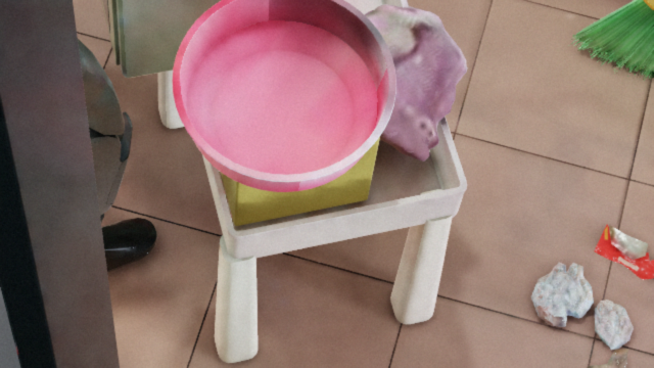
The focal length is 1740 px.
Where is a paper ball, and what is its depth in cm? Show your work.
Position in the image: (615, 336)
Edge pixels: (598, 303), (626, 342)
Apparent size = sqrt((626 - 598)**2 + (342 - 303)**2) = 48 px
True size ~ 7.5 cm
Distance from the camera = focal length * true size / apparent size = 1740 * 7.5 / 48 = 271.9 cm
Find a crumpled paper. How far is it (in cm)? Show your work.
Position in the image: (566, 293)
Edge pixels: (536, 310), (586, 280)
Apparent size = sqrt((586 - 536)**2 + (310 - 280)**2) = 58 px
True size ~ 9.4 cm
Distance from the camera = focal length * true size / apparent size = 1740 * 9.4 / 58 = 282.0 cm
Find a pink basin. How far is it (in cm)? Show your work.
Position in the image: (265, 70)
Edge pixels: (173, 96), (395, 96)
Apparent size = 395 - 173 = 222 px
True size ~ 27.9 cm
Distance from the camera = focal length * true size / apparent size = 1740 * 27.9 / 222 = 218.7 cm
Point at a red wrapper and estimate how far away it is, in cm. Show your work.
Position in the image: (612, 238)
Edge pixels: (622, 264), (636, 239)
Apparent size = sqrt((636 - 622)**2 + (264 - 239)**2) = 29 px
True size ~ 4.7 cm
Distance from the camera = focal length * true size / apparent size = 1740 * 4.7 / 29 = 282.0 cm
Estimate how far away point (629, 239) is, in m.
2.83
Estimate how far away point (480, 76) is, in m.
2.98
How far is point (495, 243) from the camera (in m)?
2.83
